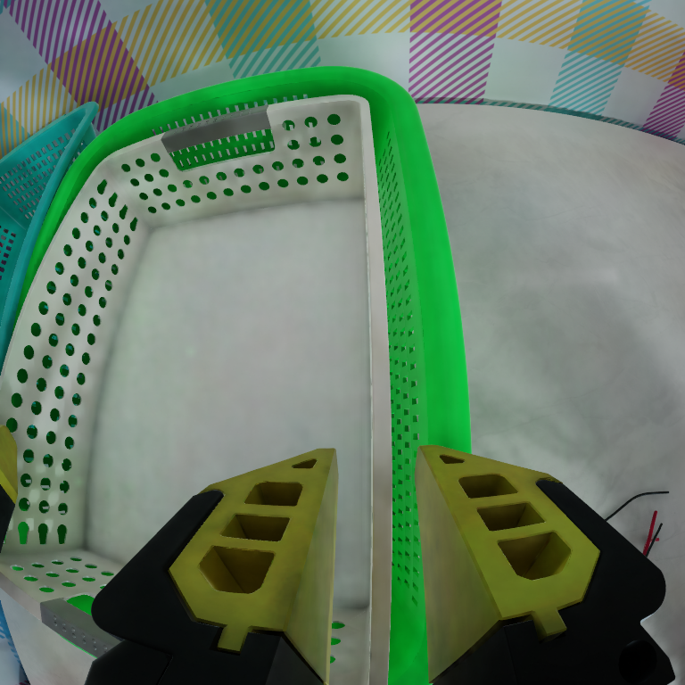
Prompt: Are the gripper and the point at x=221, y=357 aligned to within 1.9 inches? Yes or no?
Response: No

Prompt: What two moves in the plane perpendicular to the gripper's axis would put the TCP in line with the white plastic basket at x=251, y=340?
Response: Left: 2.7 inches; down: 0.8 inches

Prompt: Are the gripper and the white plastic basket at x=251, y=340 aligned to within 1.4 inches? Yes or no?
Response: No

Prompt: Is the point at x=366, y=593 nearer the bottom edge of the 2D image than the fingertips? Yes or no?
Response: Yes

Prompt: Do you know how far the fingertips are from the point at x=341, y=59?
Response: About 13.7 inches

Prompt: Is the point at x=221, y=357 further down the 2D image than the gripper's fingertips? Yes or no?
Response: No

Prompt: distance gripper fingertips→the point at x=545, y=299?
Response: About 8.0 inches

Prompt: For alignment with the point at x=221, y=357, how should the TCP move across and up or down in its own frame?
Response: Left: 3.4 inches; down: 1.1 inches

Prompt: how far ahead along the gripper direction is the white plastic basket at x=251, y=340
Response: About 4.5 inches

